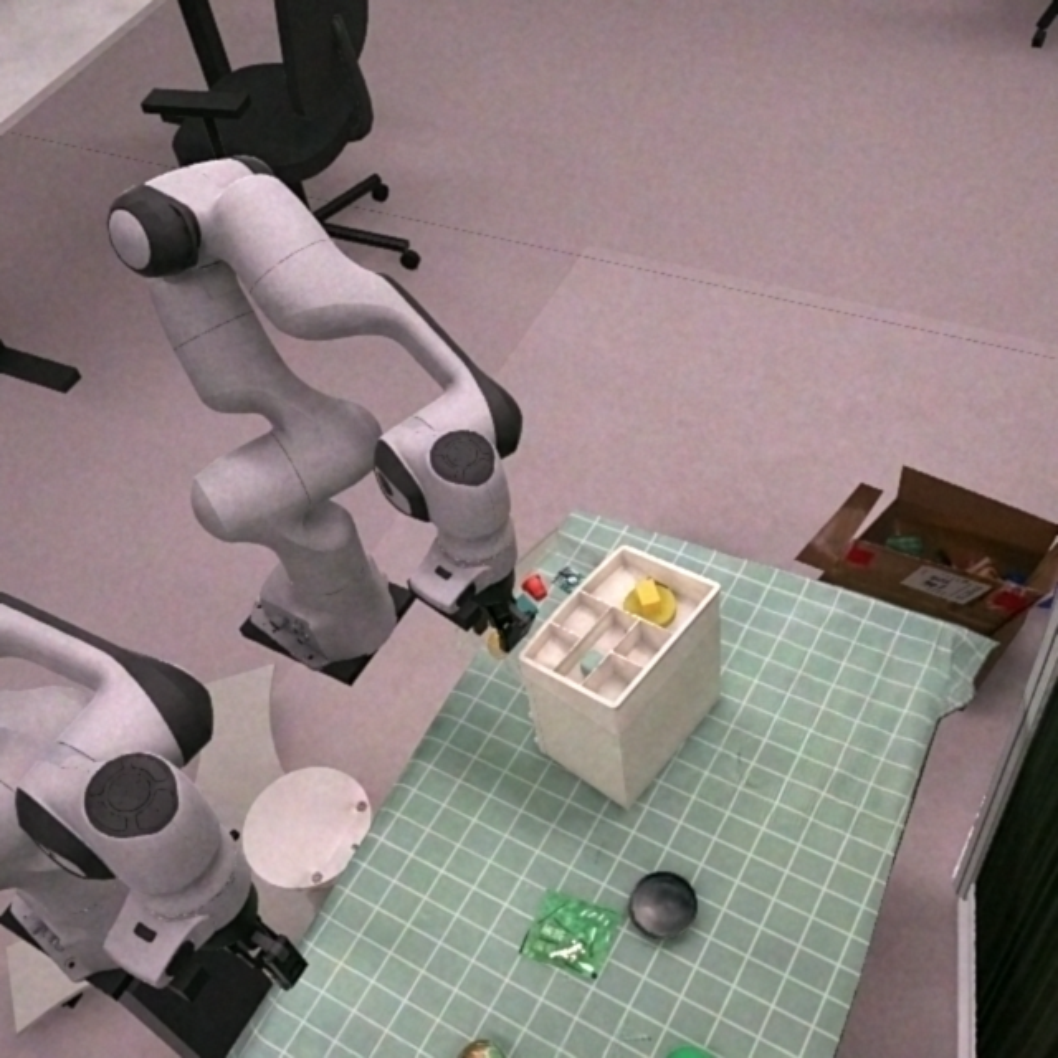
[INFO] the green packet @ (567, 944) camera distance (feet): 5
